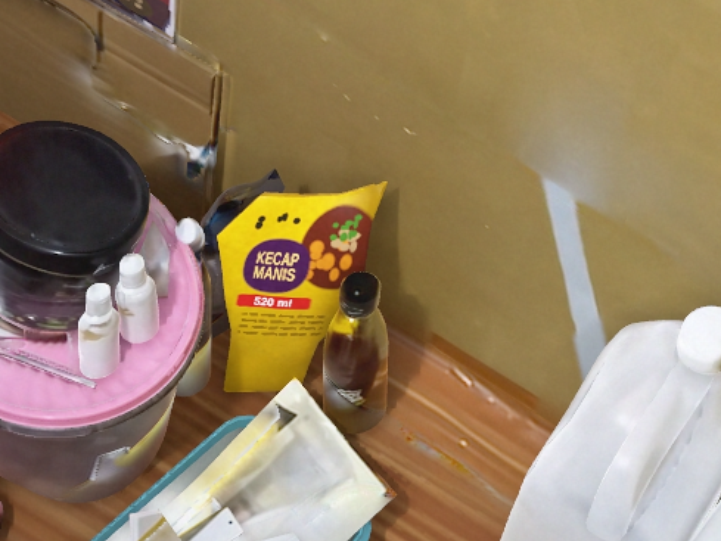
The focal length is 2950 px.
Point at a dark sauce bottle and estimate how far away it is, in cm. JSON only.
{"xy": [348, 401], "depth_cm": 239.1}
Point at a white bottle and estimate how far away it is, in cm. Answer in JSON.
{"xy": [99, 341], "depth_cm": 218.5}
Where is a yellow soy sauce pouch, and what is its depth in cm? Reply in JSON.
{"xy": [280, 243], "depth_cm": 231.3}
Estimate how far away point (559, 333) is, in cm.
236.5
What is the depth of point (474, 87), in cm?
218.2
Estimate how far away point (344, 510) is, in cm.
234.7
